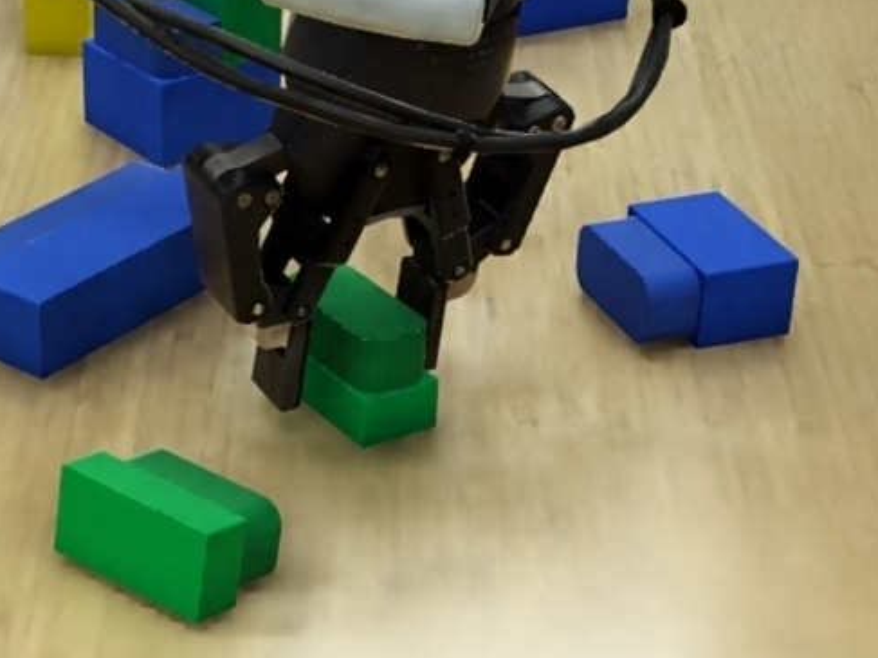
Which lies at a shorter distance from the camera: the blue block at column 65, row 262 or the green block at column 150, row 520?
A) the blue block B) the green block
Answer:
B)
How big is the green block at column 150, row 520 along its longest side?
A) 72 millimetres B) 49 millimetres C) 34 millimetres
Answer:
A)
